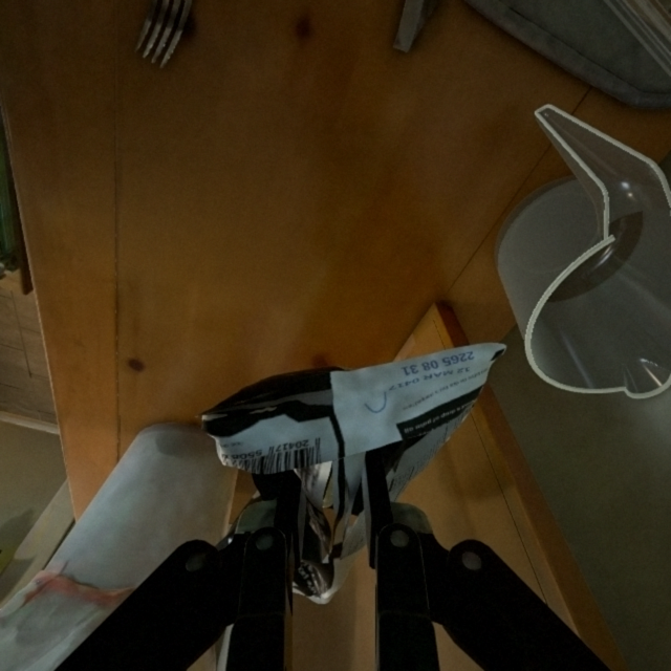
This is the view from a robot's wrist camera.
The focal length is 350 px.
What lateral offset do the fingertips have to make up to be aligned with the clear plastic jug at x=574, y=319? -> About 8 inches right, I think.
Tell me the sideways distance I'd have to cover to line up with the surface at x=497, y=39. -> From here, 4 inches right.
Shift the hand to face the surface at x=249, y=86: how much over and up or down? -> Jog 2 inches left and 7 inches up.
